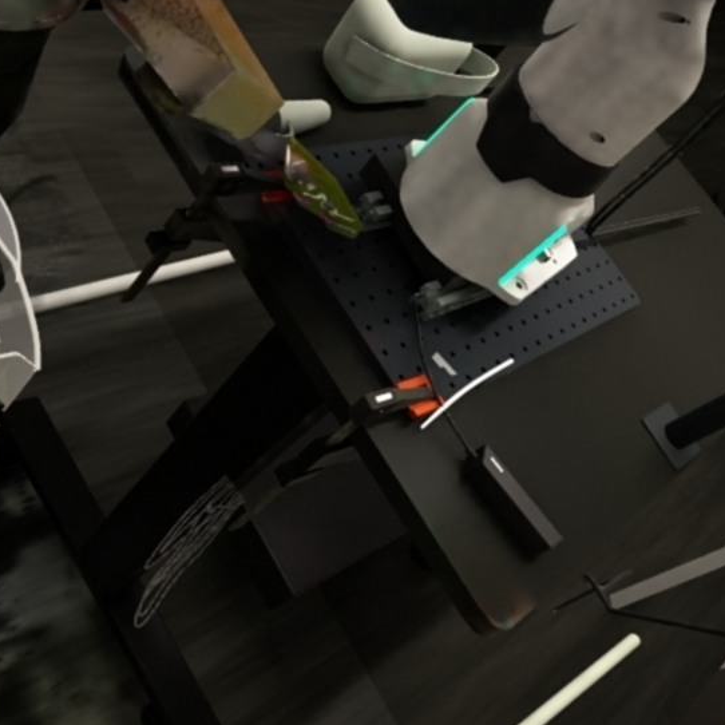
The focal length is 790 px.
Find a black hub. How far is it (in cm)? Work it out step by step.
Pixel: (512, 511)
Endpoints: (474, 460), (546, 549)
Size in pixels = √((546 - 474)² + (549 - 460)²) = 114 px
True size ≈ 9.2 cm
Distance from the camera = focal length × true size / size in pixels = 790 × 9.2 / 114 = 63.8 cm
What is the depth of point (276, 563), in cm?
132.0
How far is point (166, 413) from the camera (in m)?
1.582
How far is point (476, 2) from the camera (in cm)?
19.2
